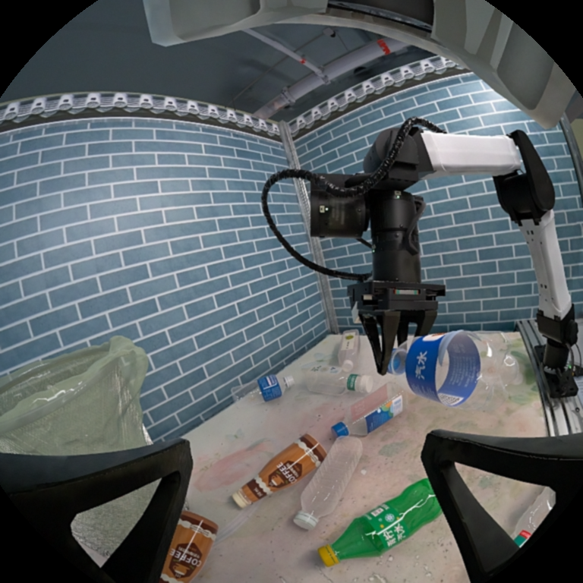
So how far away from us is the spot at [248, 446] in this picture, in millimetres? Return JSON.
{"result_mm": 412}
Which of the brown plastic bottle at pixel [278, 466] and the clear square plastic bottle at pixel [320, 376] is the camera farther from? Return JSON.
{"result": "clear square plastic bottle"}
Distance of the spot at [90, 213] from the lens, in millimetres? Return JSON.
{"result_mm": 377}
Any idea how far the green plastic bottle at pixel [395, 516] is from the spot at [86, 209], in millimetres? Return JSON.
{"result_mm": 729}
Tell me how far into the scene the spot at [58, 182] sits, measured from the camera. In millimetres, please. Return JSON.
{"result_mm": 307}
